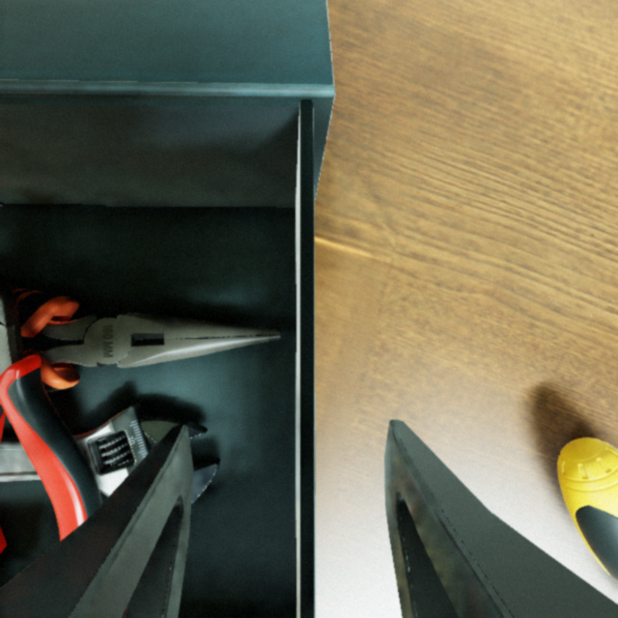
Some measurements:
farther target (the spot at (4, 179), the spot at (537, 504)) - the spot at (537, 504)
measured depth of the spot at (577, 174) - 0.17 metres
the spot at (94, 237) camera distance - 0.16 metres
measured depth of the spot at (379, 60) - 0.17 metres
the spot at (537, 504) → the spot at (4, 179) length - 0.23 metres
distance camera to the spot at (276, 267) - 0.16 metres
the spot at (94, 237) ↔ the spot at (133, 606) distance - 0.13 metres
